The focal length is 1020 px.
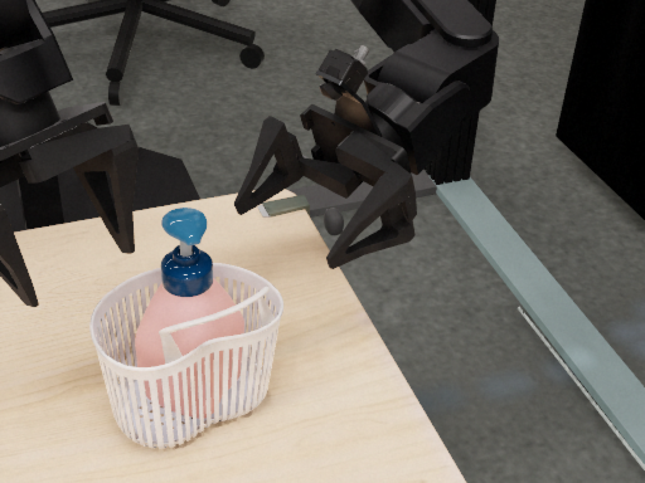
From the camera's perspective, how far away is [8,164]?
651 millimetres

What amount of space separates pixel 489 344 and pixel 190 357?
1.12m

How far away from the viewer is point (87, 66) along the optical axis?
2.51 metres

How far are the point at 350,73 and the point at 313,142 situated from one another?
4.978ft

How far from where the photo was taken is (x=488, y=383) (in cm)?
169.5

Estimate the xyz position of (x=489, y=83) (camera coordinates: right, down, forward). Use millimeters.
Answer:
(145, -137, 889)

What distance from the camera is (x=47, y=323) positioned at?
0.88 metres

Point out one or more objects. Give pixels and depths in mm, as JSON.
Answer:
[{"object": "white basket", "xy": [125, 391], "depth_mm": 729}]

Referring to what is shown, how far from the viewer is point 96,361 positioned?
842 mm

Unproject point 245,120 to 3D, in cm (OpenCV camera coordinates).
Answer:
(-17.7, -27.7, 233.3)

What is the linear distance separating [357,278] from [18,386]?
112.6 centimetres

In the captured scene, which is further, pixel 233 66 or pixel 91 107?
pixel 233 66

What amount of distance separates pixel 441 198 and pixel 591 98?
0.36m

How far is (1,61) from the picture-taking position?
1.953 ft

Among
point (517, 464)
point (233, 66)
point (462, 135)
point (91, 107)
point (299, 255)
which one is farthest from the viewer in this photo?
point (233, 66)

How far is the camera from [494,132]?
2.33 metres

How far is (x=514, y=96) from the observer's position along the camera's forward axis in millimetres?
2468

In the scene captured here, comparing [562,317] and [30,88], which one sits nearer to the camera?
[30,88]
